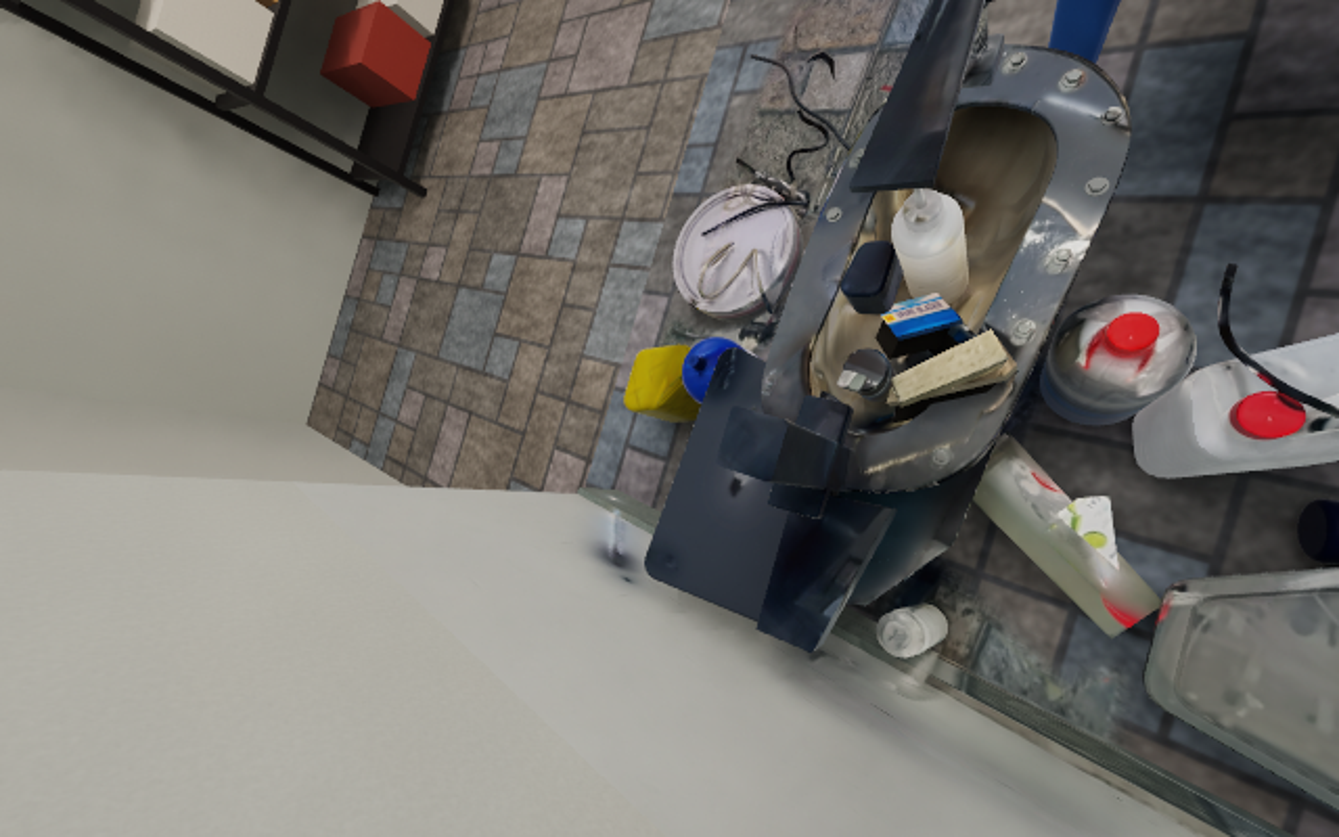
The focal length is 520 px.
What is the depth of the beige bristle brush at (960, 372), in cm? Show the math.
Actual size ≈ 10.5 cm
Edges: (895, 405), (1005, 350)
Size in pixels = √((1005 − 895)² + (405 − 350)²) = 123 px
Depth = focal length × actual size / size in pixels = 520 × 10.5 / 123 = 44.4 cm
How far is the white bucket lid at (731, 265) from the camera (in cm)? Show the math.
Actual size ≈ 26.8 cm
Edges: (707, 315), (770, 190)
Size in pixels = √((770 − 707)² + (315 − 190)²) = 140 px
Depth = focal length × actual size / size in pixels = 520 × 26.8 / 140 = 99.5 cm
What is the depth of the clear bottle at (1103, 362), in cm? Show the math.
Actual size ≈ 19.3 cm
Edges: (1046, 401), (1181, 311)
Size in pixels = √((1181 − 1046)² + (401 − 311)²) = 162 px
Depth = focal length × actual size / size in pixels = 520 × 19.3 / 162 = 62.0 cm
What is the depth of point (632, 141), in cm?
131.3
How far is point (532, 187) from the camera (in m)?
1.500
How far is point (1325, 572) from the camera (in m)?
0.538
